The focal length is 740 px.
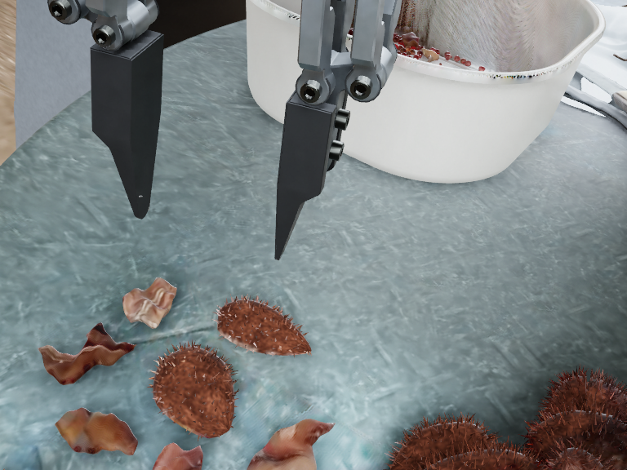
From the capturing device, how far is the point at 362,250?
37.8 cm

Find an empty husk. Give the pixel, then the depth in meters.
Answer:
(209, 401), 0.278 meters

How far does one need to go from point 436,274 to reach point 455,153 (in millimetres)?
82

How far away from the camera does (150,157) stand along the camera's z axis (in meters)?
0.234

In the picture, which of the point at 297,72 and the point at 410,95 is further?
the point at 297,72

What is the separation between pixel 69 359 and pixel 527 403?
18.9 centimetres

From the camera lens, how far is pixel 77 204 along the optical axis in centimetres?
37.6

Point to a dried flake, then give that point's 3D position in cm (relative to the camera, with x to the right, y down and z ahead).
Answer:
(137, 302), at (-7.5, 2.9, 31.6)

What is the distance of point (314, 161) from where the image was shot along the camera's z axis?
7.97 inches

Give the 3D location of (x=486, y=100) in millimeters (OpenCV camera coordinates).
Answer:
(92, -71, 394)

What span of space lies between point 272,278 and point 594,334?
0.156 meters

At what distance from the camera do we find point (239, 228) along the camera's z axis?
37.8 centimetres

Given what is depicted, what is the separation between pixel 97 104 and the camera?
21.2 cm

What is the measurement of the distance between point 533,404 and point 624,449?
0.074m

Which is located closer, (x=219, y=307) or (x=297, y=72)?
(x=219, y=307)

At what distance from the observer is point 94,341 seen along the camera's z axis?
29.6cm

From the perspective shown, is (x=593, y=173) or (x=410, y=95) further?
(x=593, y=173)

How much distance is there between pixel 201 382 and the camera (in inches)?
11.10

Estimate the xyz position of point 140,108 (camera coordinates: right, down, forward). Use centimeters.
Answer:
(-5.0, -3.7, 21.5)
